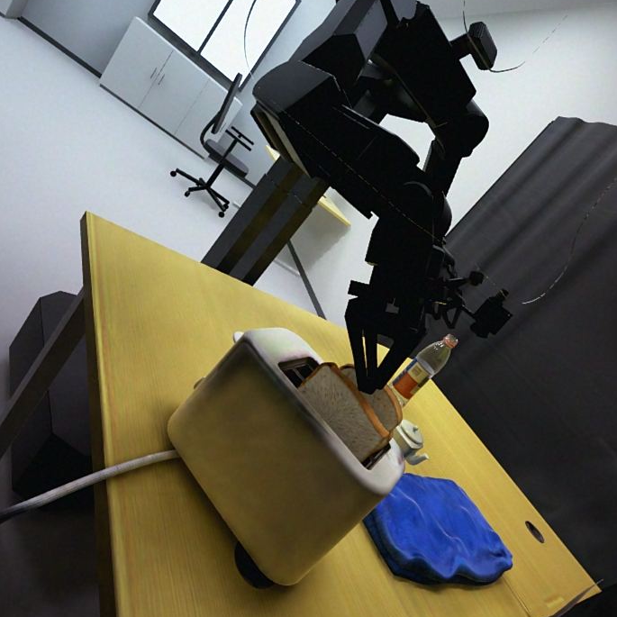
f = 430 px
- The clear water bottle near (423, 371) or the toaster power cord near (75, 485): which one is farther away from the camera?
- the clear water bottle
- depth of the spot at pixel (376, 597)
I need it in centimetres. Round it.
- 52 cm
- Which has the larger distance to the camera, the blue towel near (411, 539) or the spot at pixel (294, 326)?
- the spot at pixel (294, 326)
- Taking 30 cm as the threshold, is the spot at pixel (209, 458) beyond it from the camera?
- yes
